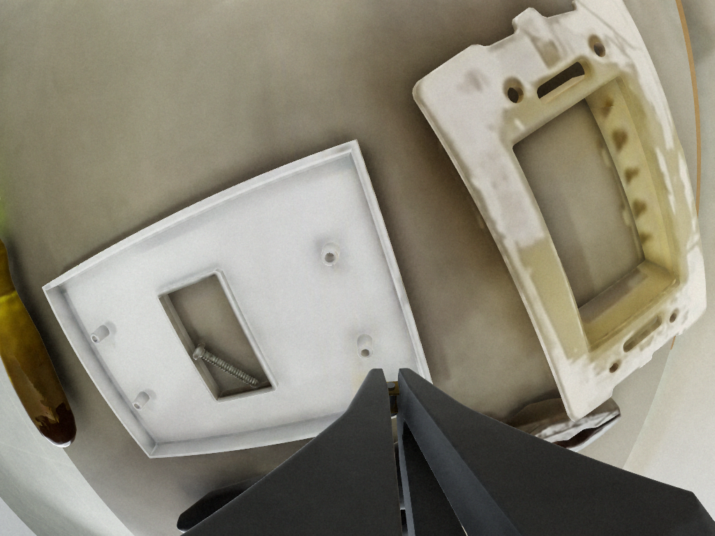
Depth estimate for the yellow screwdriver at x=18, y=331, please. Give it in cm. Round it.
9 centimeters
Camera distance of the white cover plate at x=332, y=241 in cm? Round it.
10 centimeters
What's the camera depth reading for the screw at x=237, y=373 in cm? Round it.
11 centimeters
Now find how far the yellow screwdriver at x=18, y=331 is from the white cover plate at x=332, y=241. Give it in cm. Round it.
13 centimeters
